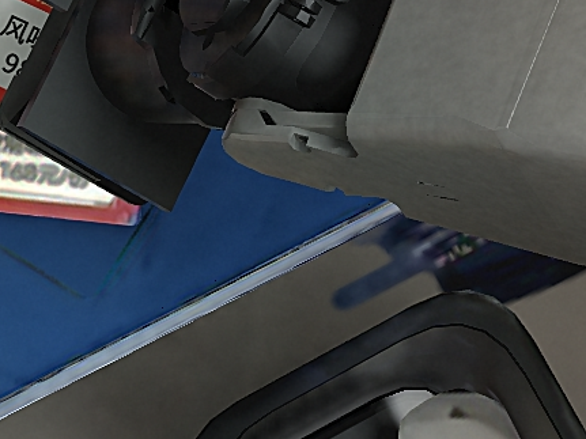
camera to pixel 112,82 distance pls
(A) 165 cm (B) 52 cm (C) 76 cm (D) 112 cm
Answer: D
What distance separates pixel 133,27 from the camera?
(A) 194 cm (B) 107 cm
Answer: B
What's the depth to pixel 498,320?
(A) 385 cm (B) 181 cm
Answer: B
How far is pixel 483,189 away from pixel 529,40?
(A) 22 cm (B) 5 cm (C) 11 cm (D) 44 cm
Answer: B
